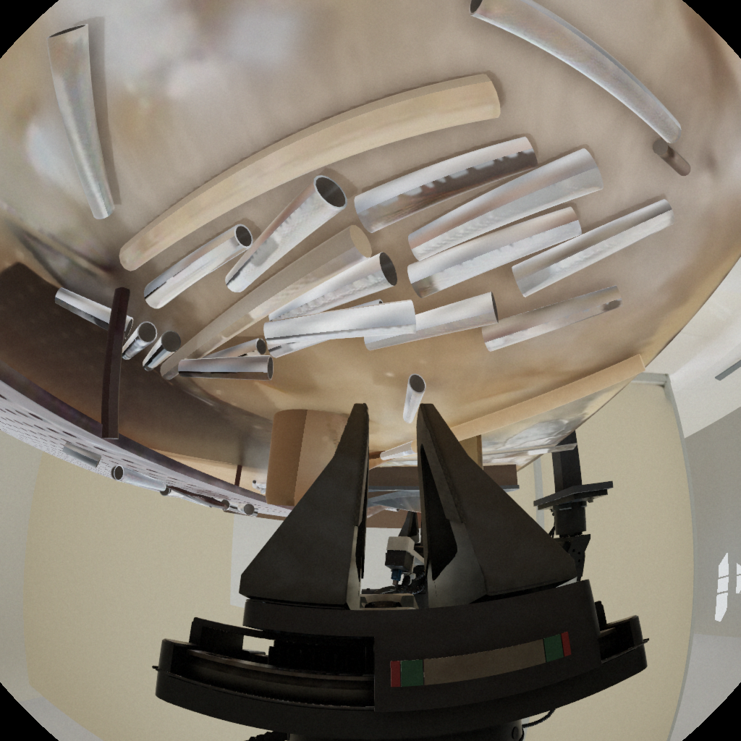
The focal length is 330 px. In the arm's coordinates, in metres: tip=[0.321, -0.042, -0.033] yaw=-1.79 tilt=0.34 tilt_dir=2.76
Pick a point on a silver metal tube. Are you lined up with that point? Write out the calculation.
Silver metal tube: pixel (409, 409)
Going straight down, the gripper lands at: (394, 379)
Offset right in the picture ≈ 0.007 m
Offset up in the picture ≈ -0.015 m
Picture right, in the arm's axes = (cos(yaw), sin(yaw)) = (cos(-1.79), sin(-1.79)) = (-0.217, -0.976)
Picture up, in the arm's axes = (-sin(yaw), cos(yaw)) = (0.976, -0.217)
Move = offset right · picture right + offset up · picture up = 0.007 · (-0.217, -0.976) + (-0.015) · (0.976, -0.217) = (-0.016, -0.004) m
Target = tip + move = (0.321, -0.042) + (-0.016, -0.004) = (0.305, -0.046) m
Distance to move = √((-0.016)² + (-0.004)²) = 0.016 m
Lined up (within 0.02 m)? 0.016 < 0.02, so yes
